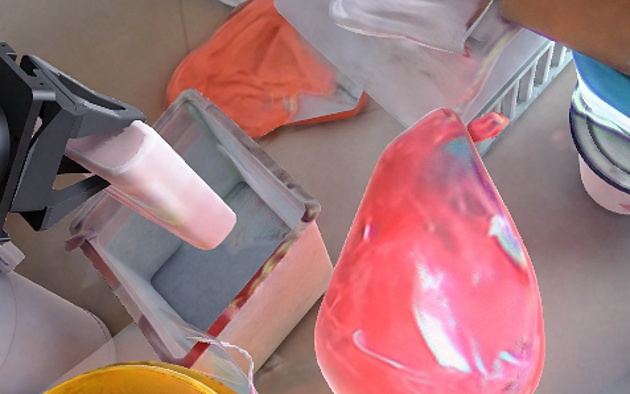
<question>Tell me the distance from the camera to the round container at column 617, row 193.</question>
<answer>That's 72.3 cm.</answer>
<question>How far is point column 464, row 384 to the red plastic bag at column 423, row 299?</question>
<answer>My estimate is 7.0 cm.</answer>
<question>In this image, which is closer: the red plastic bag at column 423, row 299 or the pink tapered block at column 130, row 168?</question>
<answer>Looks like the pink tapered block.</answer>
